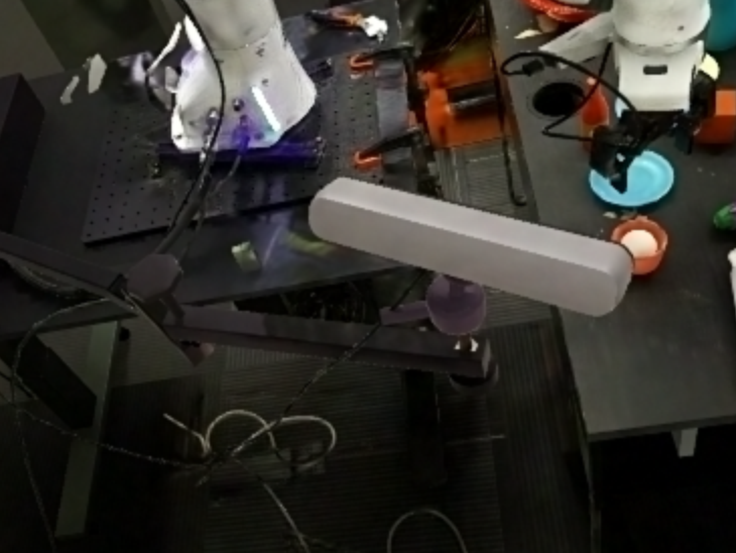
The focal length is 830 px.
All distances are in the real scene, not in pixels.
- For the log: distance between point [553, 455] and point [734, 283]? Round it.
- 3 ft
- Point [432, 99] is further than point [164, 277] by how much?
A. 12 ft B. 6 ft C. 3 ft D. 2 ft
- B
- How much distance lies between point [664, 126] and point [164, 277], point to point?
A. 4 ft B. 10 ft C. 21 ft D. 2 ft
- D
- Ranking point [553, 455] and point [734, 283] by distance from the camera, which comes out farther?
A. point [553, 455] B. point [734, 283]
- A
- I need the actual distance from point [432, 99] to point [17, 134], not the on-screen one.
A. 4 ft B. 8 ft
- A
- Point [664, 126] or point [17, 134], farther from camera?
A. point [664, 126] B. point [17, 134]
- B
